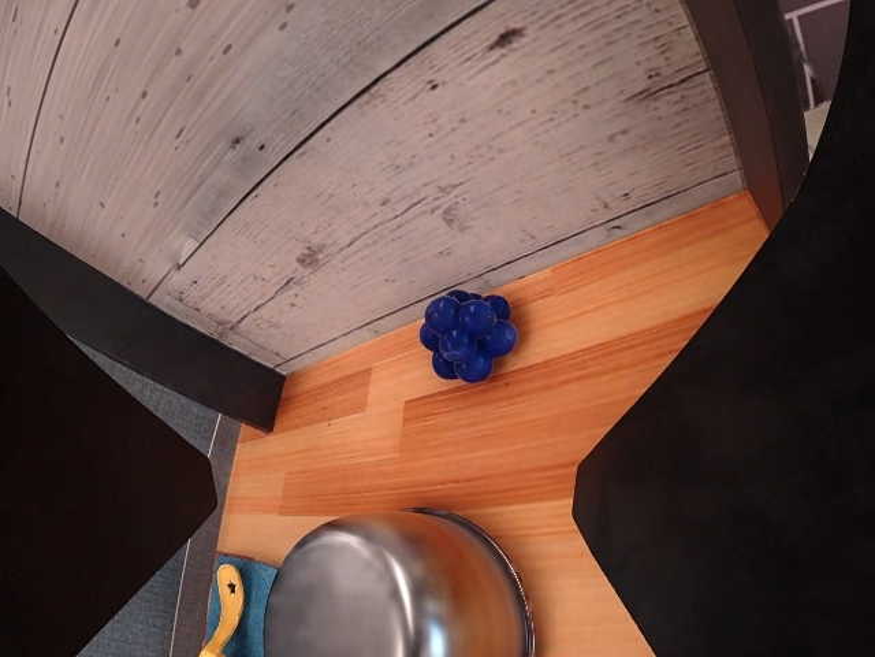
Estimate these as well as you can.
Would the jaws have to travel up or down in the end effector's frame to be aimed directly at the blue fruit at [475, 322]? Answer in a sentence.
To aim directly at the blue fruit at [475, 322], the end effector must shift, in its own frame, up.

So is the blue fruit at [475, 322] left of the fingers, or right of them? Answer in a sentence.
Horizontally, the blue fruit at [475, 322] is offset from the gripper to the right.

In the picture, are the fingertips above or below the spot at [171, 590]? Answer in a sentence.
The fingertips appear above the spot at [171, 590] in the picture.

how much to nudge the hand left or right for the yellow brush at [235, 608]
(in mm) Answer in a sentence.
In the left-right direction, the yellow brush at [235, 608] is displaced from the claw by 116 millimetres left.

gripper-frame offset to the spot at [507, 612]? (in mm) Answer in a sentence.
In the end effector's own frame, reaching the spot at [507, 612] takes a move of 34 millimetres right, 70 millimetres down and 39 millimetres forward.

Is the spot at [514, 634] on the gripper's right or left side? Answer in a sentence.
The spot at [514, 634] lies to the gripper's right.

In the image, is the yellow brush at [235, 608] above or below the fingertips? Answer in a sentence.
In the image, the yellow brush at [235, 608] is below the fingertips.

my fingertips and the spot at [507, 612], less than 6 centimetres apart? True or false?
false

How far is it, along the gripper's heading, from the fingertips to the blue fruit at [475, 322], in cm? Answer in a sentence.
The along-axis distance from the fingertips to the blue fruit at [475, 322] works out to 10.9 centimetres.

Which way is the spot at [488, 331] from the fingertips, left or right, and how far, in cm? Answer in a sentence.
With respect to the gripper tips, the lateral displacement of the spot at [488, 331] is 3.2 centimetres right.

